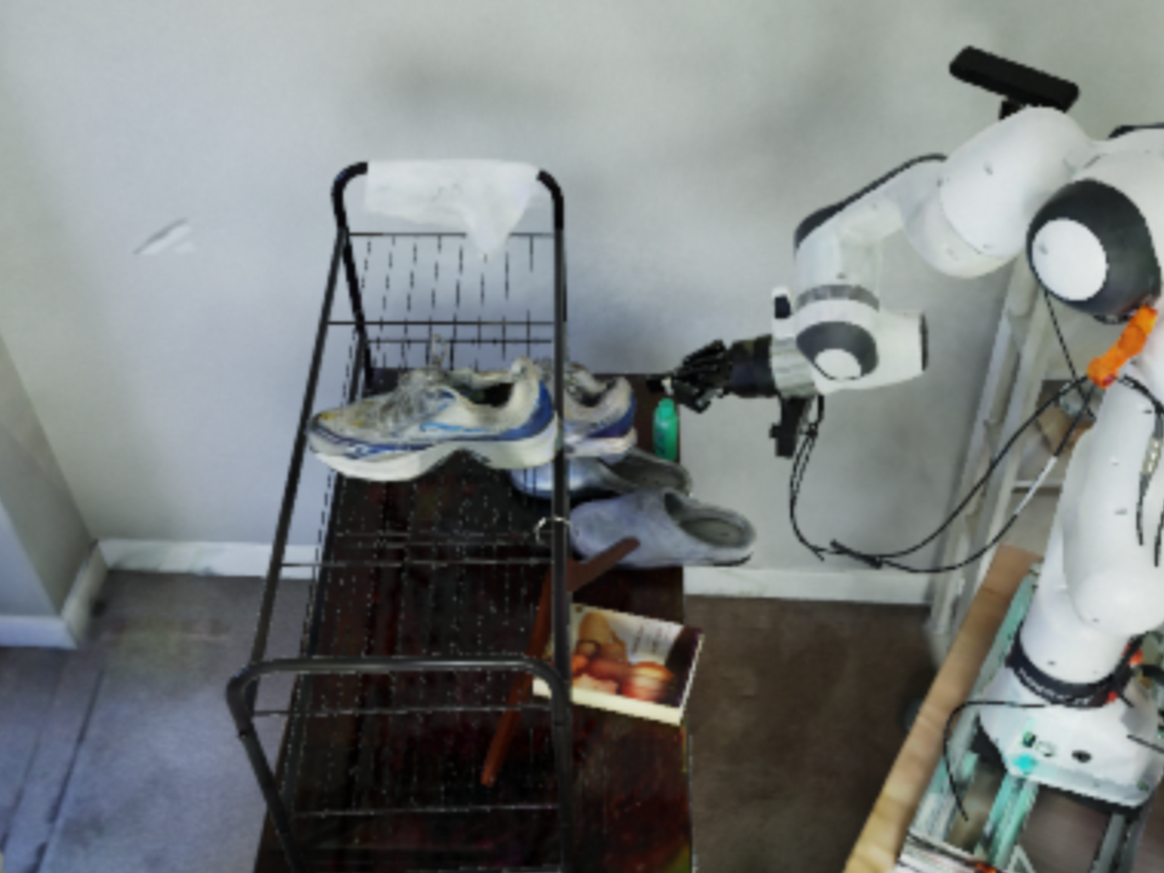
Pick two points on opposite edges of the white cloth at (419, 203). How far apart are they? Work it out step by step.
Actual size ~ 20.5 cm
Edge pixels: (364, 198), (523, 214)
Size in pixels = sqrt((523 - 364)**2 + (214 - 198)**2) = 160 px
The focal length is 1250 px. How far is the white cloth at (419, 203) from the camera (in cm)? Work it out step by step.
Distance from the camera = focal length * actual size / size in pixels = 1250 * 20.5 / 160 = 160.2 cm
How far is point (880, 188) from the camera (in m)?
1.292
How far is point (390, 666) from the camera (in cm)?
107.8
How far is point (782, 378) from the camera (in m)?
1.473
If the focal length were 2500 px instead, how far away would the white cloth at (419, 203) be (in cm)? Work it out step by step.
Distance from the camera = focal length * actual size / size in pixels = 2500 * 20.5 / 160 = 320.3 cm
